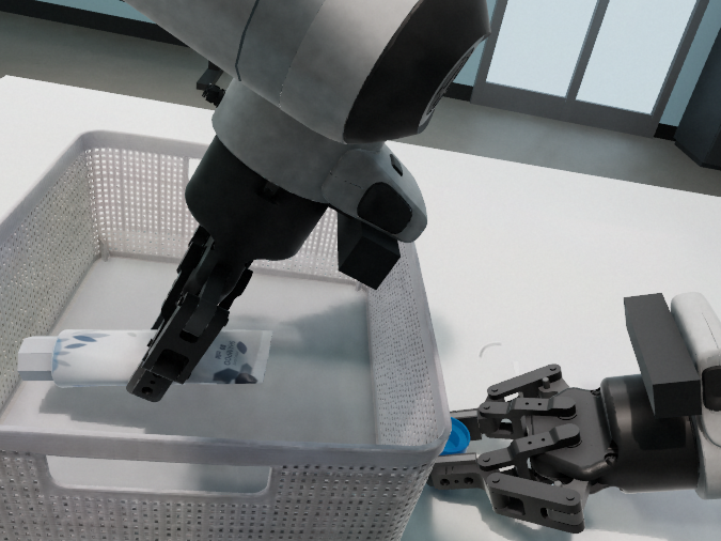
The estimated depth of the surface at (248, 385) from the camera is 51.6 cm.
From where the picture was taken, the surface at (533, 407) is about 45.3 cm away.
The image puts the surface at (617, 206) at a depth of 98.1 cm.
